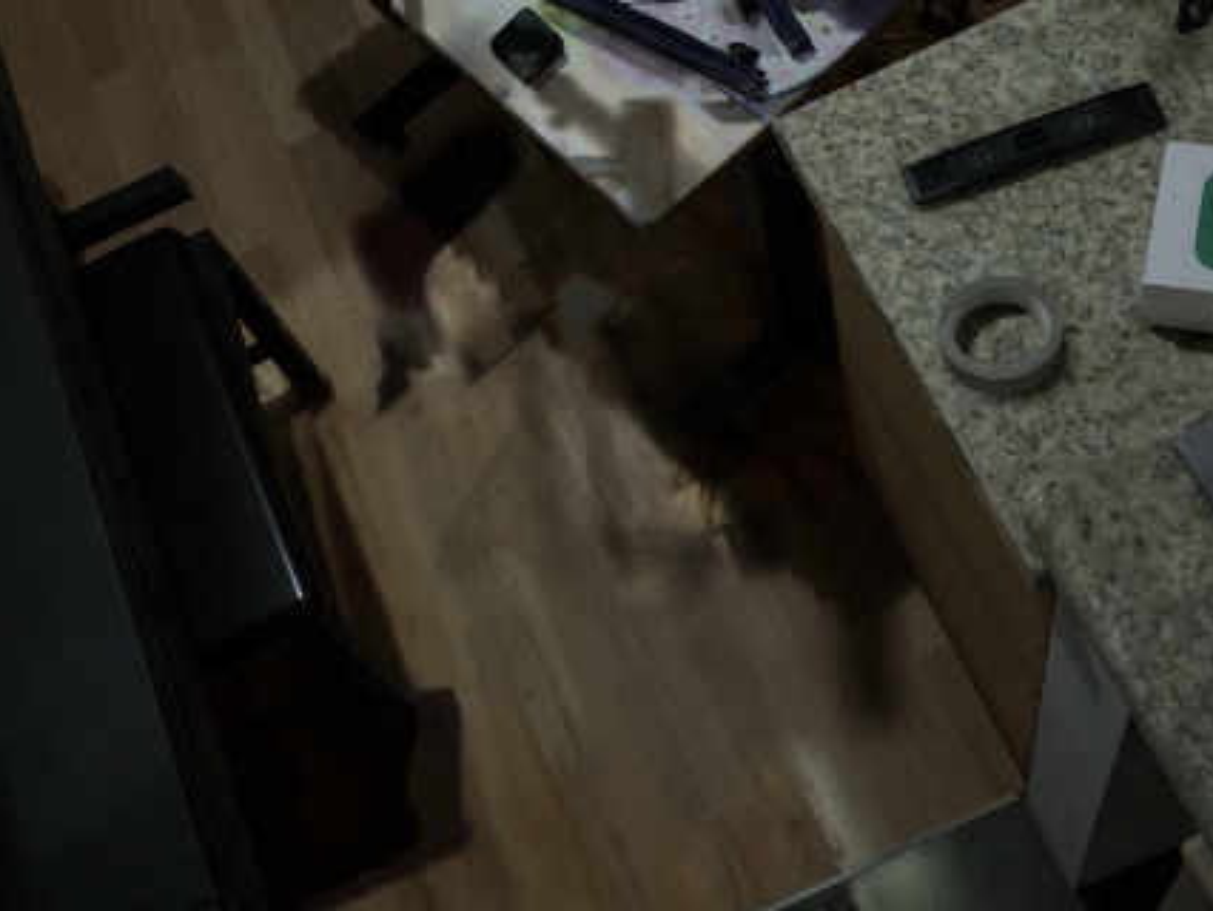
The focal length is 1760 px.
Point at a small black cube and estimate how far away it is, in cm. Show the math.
Pixel: (531, 52)
Opposite edges: (506, 68), (549, 26)
Size in the image = √((549 - 506)² + (68 - 26)²) = 60 px
Real size ≈ 6.3 cm
Distance = focal length · real size / size in the image = 1760 · 6.3 / 60 = 184.8 cm
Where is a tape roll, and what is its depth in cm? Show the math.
Pixel: (980, 288)
Opposite edges: (939, 335), (1062, 335)
Size in the image = 1062 - 939 = 123 px
Real size ≈ 9.8 cm
Distance = focal length · real size / size in the image = 1760 · 9.8 / 123 = 140.2 cm
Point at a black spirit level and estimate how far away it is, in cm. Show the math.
Pixel: (961, 166)
Opposite edges: (905, 187), (1156, 99)
Size in the image = √((1156 - 905)² + (187 - 99)²) = 266 px
Real size ≈ 22.8 cm
Distance = focal length · real size / size in the image = 1760 · 22.8 / 266 = 150.9 cm
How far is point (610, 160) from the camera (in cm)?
177.7
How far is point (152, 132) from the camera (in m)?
2.881
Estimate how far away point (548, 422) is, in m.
2.510
